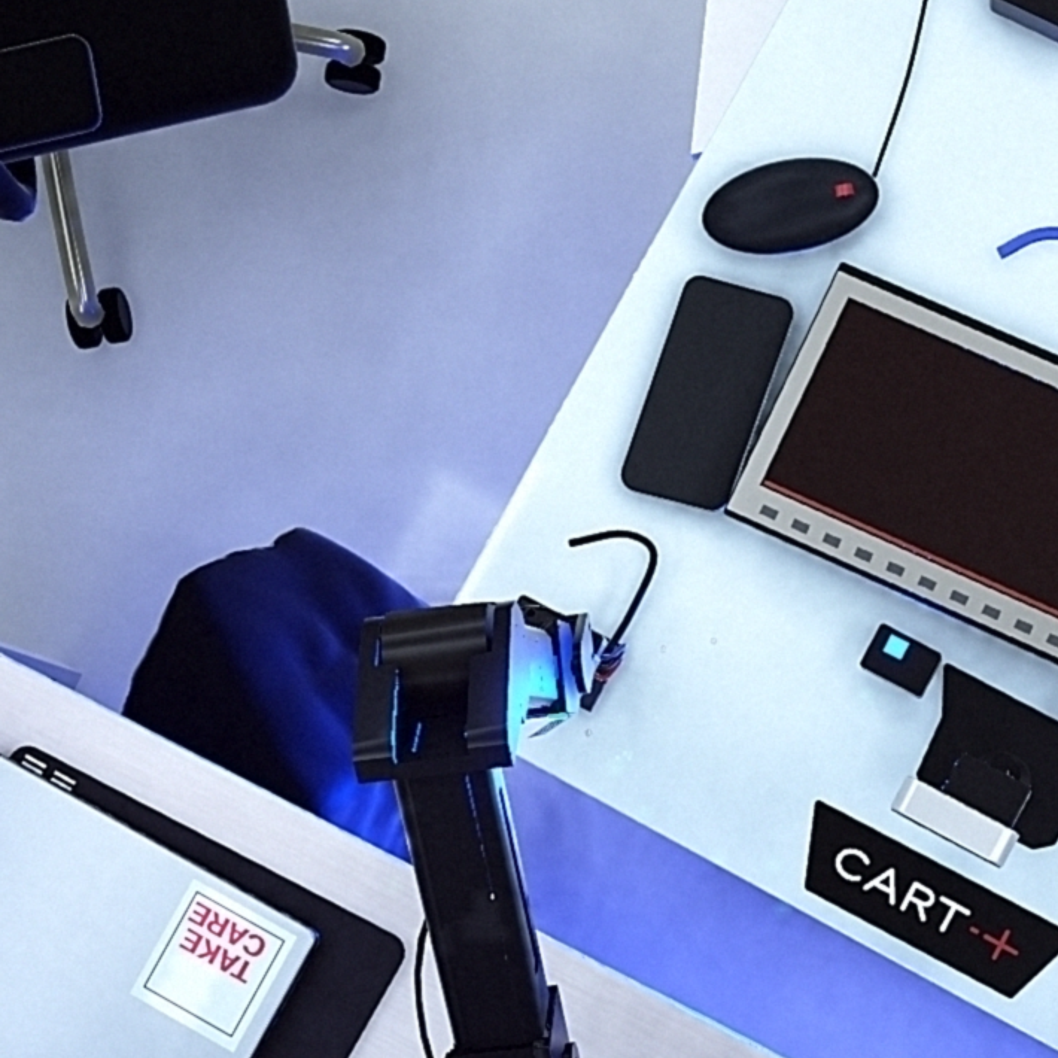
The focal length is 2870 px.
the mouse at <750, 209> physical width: 0.07 meters.
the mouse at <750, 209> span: 0.13 meters.
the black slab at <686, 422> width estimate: 0.08 meters.
